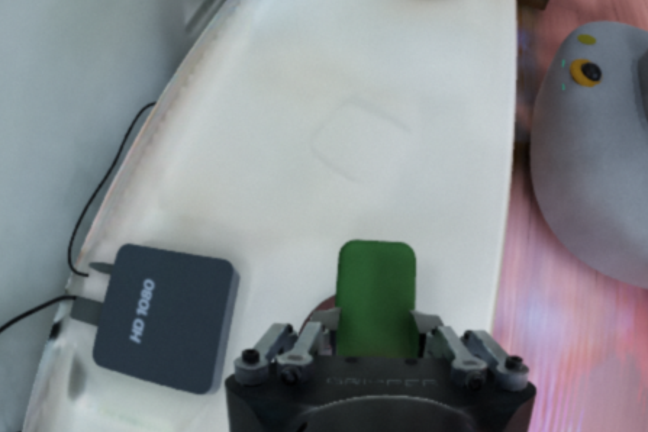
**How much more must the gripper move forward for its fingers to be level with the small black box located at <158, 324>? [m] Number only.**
0.036

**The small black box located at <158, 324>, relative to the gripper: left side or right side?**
left

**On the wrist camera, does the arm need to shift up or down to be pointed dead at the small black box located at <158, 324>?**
down

